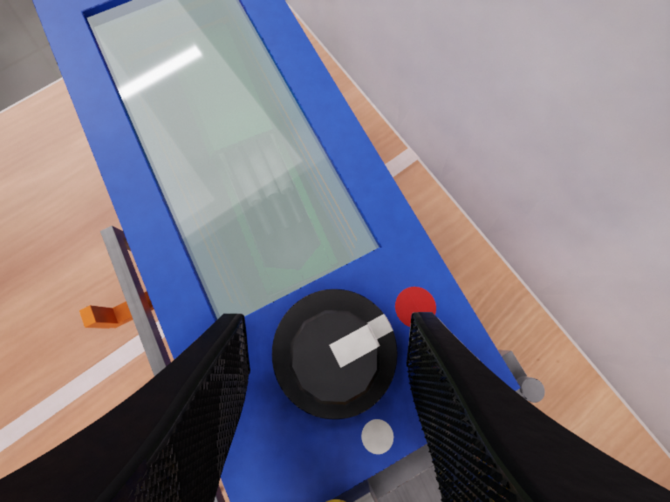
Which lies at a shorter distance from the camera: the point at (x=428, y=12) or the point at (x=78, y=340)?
The point at (x=428, y=12) is in front.
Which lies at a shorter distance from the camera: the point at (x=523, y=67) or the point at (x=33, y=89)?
The point at (x=523, y=67) is in front.
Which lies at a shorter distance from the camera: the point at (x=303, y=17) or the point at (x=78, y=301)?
The point at (x=78, y=301) is in front.
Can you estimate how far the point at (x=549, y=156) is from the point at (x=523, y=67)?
Straight line: 4.3 centimetres.
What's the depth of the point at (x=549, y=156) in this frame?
I'd estimate 16.4 centimetres.
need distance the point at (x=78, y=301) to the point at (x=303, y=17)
About 28.2 centimetres.
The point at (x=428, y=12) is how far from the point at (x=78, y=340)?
About 29.0 centimetres, straight-line.
